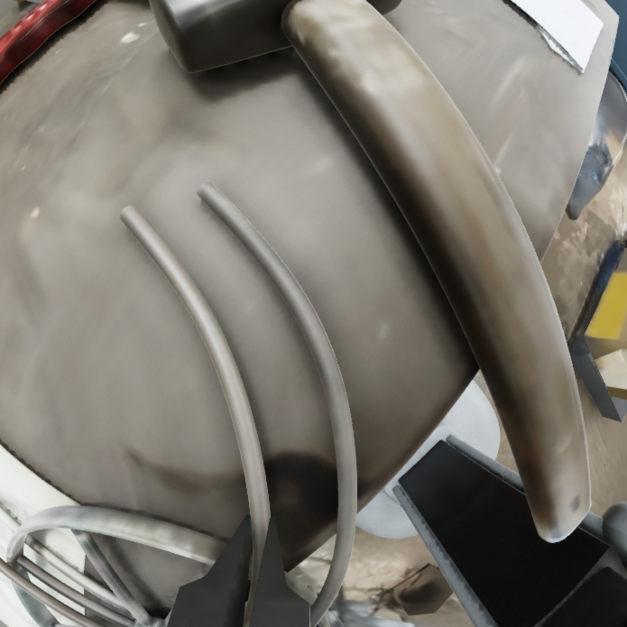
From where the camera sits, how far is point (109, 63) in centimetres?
8.8

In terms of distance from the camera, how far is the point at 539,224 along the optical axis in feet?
0.362

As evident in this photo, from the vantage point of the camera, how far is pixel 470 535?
37.5 centimetres

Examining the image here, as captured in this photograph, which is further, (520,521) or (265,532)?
(520,521)

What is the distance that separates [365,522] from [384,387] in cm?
90.2

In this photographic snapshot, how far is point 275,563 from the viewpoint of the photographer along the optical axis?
2.49 inches

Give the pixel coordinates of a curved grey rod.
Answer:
(339, 563)

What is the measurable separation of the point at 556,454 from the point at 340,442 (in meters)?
0.087

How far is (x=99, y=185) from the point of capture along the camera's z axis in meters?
0.090

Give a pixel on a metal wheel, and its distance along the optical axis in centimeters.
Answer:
(96, 519), 7.6 centimeters

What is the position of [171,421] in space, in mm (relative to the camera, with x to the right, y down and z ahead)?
(-47, 36, 94)

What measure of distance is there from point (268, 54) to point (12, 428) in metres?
0.189

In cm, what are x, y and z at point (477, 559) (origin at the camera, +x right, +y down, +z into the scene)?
(23.6, 35.8, 31.8)

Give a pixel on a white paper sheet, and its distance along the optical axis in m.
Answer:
(579, 62), 0.114 m

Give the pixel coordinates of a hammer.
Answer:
(402, 106)

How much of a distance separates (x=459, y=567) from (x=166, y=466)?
1.584ft

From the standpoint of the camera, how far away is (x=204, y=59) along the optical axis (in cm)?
7.9

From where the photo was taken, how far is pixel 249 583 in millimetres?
97

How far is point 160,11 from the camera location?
0.192 feet

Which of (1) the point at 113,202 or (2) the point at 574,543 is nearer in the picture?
(1) the point at 113,202

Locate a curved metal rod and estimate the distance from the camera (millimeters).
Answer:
(202, 308), 85 millimeters

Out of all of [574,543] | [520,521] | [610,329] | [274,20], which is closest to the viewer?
[274,20]
